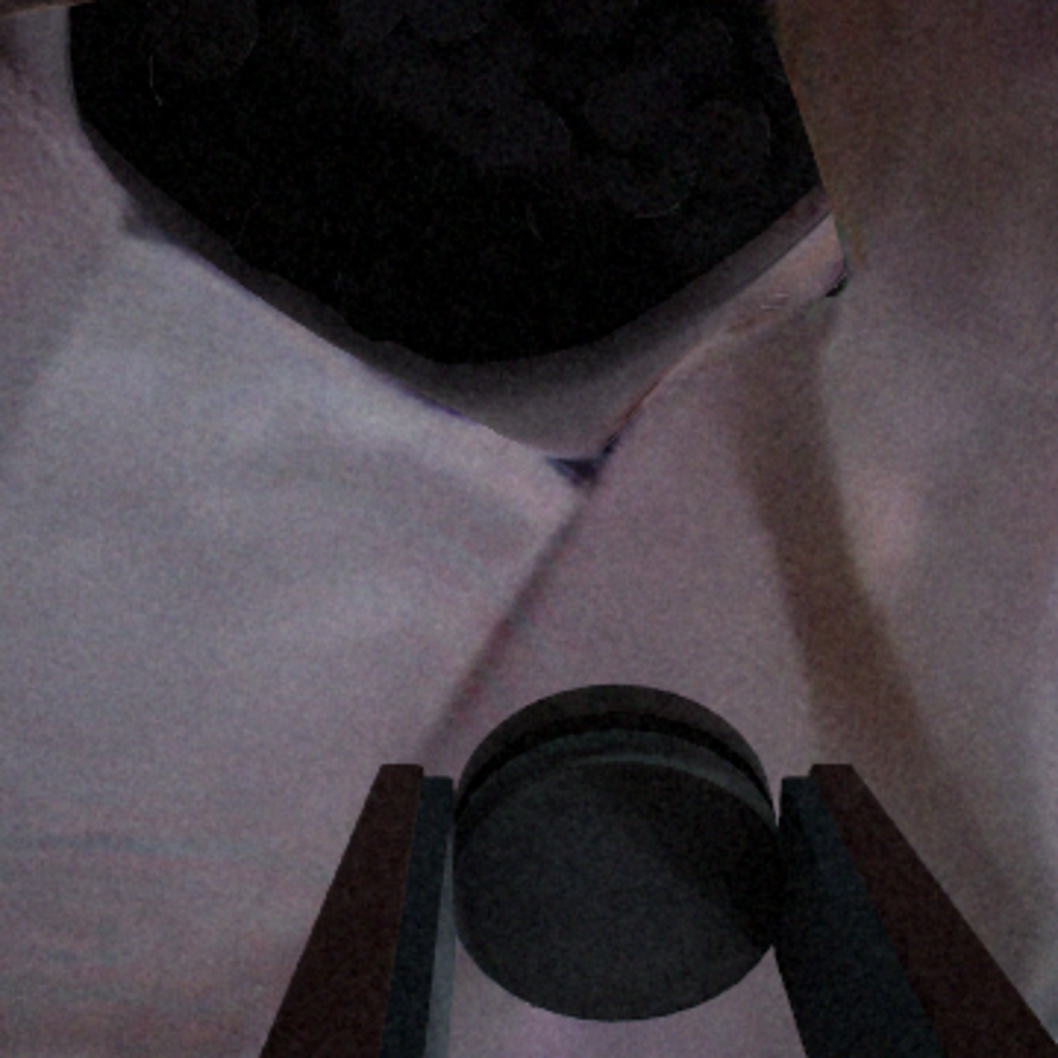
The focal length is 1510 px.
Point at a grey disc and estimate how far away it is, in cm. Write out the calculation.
Position in the image: (603, 909)
Endpoints: (618, 685), (618, 1021)
Span in pixels = 1021 - 685 = 336 px
Real span ≈ 3.5 cm
Distance from the camera = focal length · real span / span in pixels = 1510 · 3.5 / 336 = 15.7 cm
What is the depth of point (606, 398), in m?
0.393
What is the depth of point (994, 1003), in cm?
10.6
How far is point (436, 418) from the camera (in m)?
0.312
